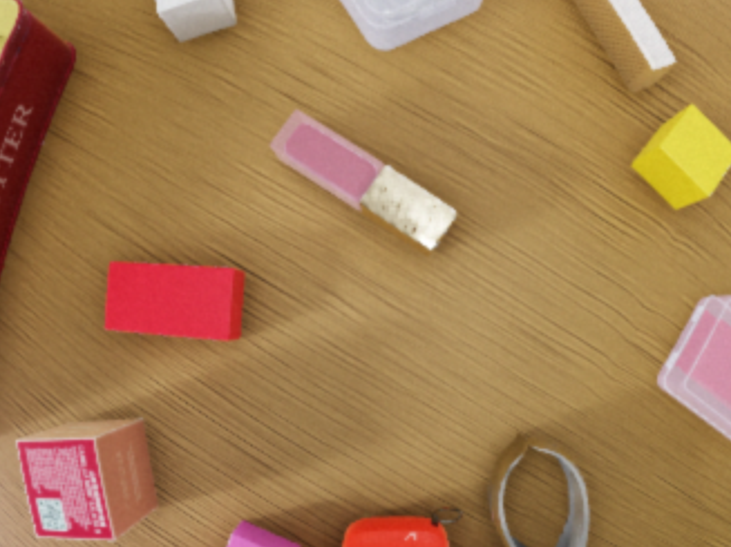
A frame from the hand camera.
> How much jaw opening does the pink lip gloss require? Round it.
The pink lip gloss has a width of 2 cm.
> From the image, estimate how long the pink lip gloss really is. Round it.
Measured along its longest side, the pink lip gloss is about 8 cm.
> What's the camera's distance to the carton box at (108, 485)? Round it.
The carton box at (108, 485) has a depth from the camera of 20 cm.
